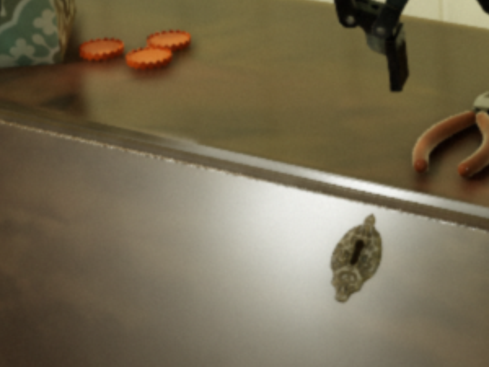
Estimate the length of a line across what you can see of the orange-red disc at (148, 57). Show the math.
Physical span ≈ 3.2 cm
Edge pixels: (127, 62), (170, 53)
Span in the image = sqrt((170 - 127)^2 + (62 - 53)^2) = 44 px
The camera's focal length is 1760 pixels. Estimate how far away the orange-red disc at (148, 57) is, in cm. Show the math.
Depth = focal length * physical span / span in the image = 1760 * 3.2 / 44 = 128.0 cm
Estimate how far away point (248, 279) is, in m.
1.044
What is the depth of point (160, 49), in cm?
126.5
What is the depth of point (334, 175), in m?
1.069
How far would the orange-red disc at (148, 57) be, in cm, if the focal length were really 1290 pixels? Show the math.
Depth = focal length * physical span / span in the image = 1290 * 3.2 / 44 = 93.8 cm
